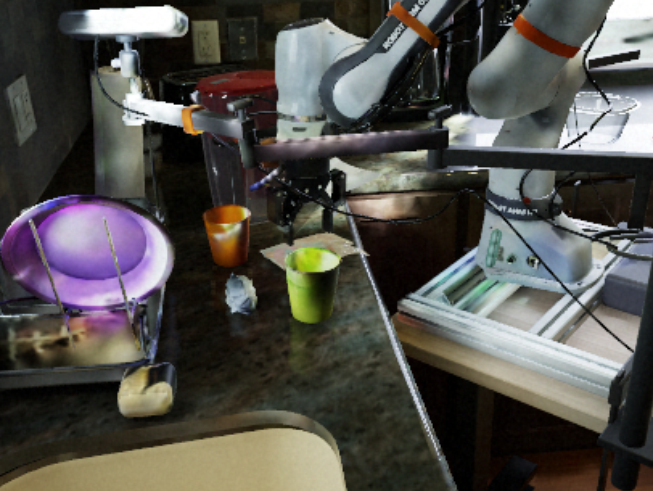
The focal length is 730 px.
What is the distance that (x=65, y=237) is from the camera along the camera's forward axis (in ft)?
2.58

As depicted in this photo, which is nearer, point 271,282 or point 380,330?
point 380,330

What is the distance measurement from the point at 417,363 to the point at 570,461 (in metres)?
0.62

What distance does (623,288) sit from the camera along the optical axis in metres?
1.23

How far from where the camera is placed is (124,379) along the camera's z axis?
2.807 feet

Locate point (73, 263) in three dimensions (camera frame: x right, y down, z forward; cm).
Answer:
(-28.8, 2.0, 81.7)

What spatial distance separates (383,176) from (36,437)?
3.138 ft

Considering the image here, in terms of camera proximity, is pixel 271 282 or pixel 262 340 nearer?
pixel 262 340

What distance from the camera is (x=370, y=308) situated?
1.07 meters

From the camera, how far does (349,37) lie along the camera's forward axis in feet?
3.45

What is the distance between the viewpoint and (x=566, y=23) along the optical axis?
1.09 meters

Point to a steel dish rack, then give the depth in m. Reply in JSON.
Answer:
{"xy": [58, 346], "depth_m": 0.851}

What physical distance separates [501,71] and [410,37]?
0.772 feet

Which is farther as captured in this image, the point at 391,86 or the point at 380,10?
the point at 380,10

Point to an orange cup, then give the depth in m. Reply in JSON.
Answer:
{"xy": [225, 245], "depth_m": 1.173}

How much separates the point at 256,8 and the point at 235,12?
0.193 ft

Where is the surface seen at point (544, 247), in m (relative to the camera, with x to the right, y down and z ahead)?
(0.368, 0.003, 1.248)

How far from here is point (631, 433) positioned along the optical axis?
93.2cm

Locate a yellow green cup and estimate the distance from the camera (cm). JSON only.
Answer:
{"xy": [303, 282], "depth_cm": 99.9}

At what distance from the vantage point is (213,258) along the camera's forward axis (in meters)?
1.23
